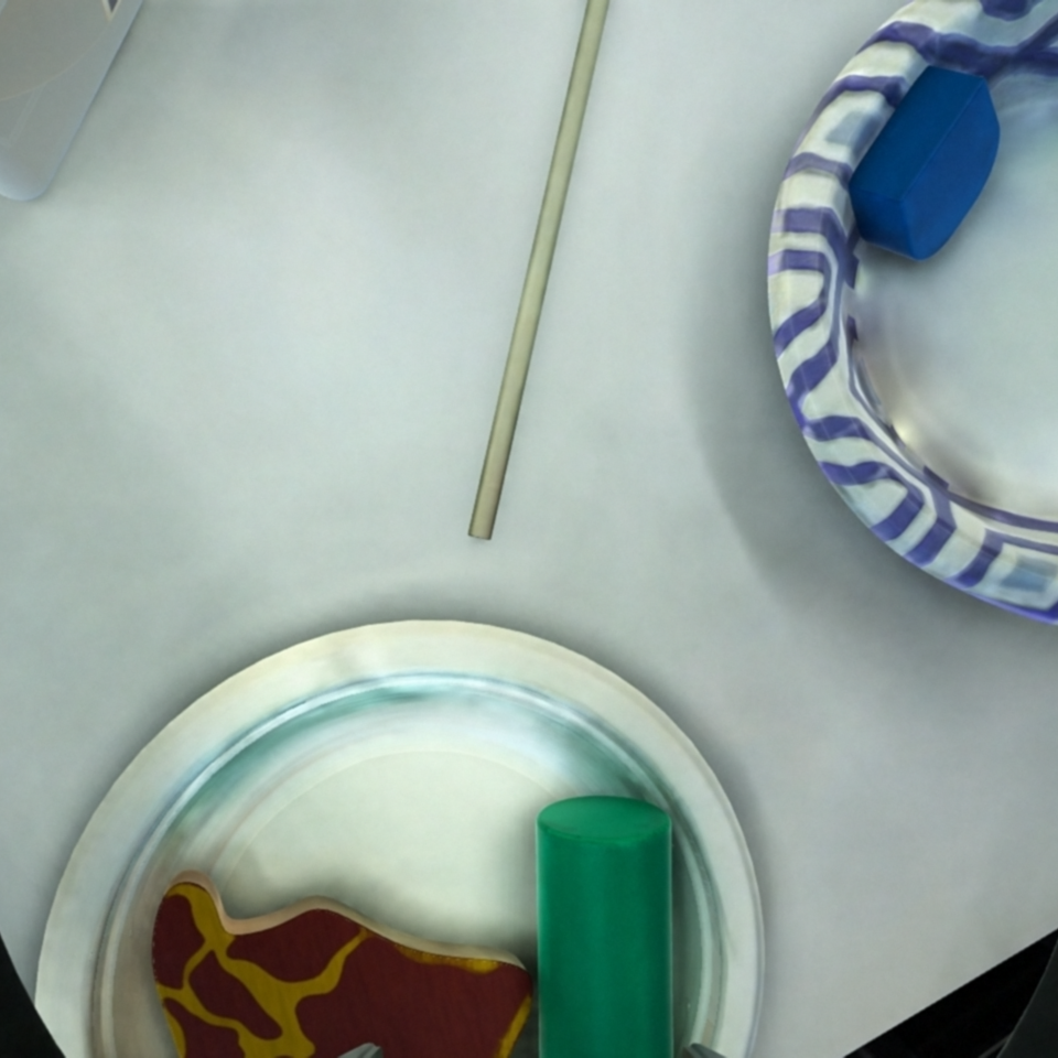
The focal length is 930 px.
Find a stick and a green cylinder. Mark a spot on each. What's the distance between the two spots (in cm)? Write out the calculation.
Stick: pixel (511, 388), depth ≈ 21.3 cm
Green cylinder: pixel (590, 975), depth ≈ 18.6 cm
Difference across the image ≈ 12.3 cm
Depth difference = 21.3 - 18.6 = 2.7 cm
Total distance = sqrt(difference across the image^2 + depth difference^2) = sqrt(12.3^2 + 2.7^2) = 12.6 cm
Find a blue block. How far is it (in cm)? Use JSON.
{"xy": [952, 131], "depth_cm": 19.5}
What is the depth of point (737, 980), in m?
0.204
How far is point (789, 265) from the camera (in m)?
0.197
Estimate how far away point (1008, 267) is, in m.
0.228
